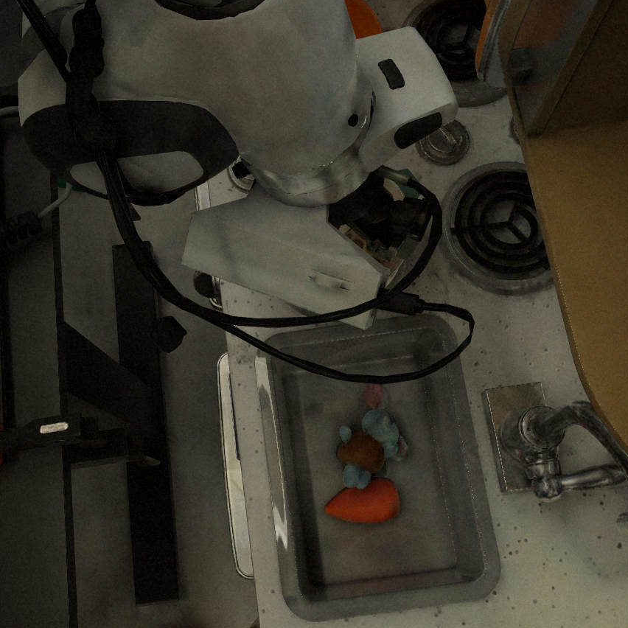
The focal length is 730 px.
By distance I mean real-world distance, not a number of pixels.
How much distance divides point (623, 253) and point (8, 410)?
0.427m

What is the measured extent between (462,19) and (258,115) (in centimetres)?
48.5

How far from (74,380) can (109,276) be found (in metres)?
0.537

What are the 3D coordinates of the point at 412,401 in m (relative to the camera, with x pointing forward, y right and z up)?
(0.728, 0.098, -0.087)

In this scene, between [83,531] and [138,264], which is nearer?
[138,264]

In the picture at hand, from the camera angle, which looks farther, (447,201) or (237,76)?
(447,201)

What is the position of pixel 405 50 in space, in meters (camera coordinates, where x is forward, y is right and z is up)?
(0.438, 0.054, 0.156)

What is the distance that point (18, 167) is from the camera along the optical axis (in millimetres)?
579

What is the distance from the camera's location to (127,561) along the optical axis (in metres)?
1.166

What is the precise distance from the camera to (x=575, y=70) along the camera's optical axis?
402 millimetres

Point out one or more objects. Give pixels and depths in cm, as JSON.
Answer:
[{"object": "tap lever", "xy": [586, 479], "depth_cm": 58.7}, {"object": "orange carrot toy", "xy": [373, 498], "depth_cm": 68.4}]

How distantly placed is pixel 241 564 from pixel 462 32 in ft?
1.950

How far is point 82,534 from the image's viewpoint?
46.40 inches

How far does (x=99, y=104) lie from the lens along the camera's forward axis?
34.0 cm

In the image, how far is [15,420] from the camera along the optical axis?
522 mm

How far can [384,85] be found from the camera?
1.404ft

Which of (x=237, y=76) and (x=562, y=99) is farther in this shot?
(x=562, y=99)

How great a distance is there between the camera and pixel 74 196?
1.351 metres
